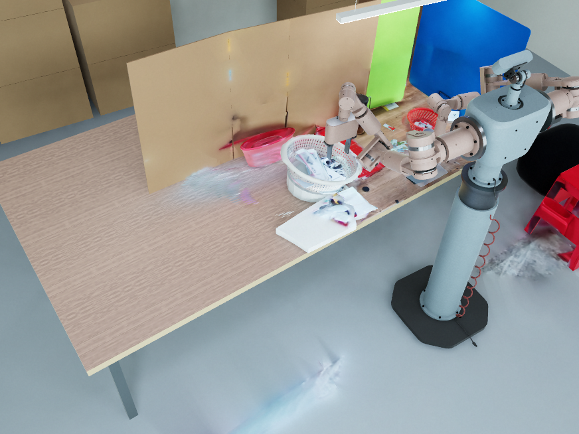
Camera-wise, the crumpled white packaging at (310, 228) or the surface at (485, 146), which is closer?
the surface at (485, 146)
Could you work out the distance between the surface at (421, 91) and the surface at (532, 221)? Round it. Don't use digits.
one hundred one centimetres
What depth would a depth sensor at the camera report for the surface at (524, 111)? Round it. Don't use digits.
two hundred two centimetres
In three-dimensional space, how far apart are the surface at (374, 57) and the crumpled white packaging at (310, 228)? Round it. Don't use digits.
ninety-five centimetres
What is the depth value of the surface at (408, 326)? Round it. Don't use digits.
two hundred eighty-nine centimetres
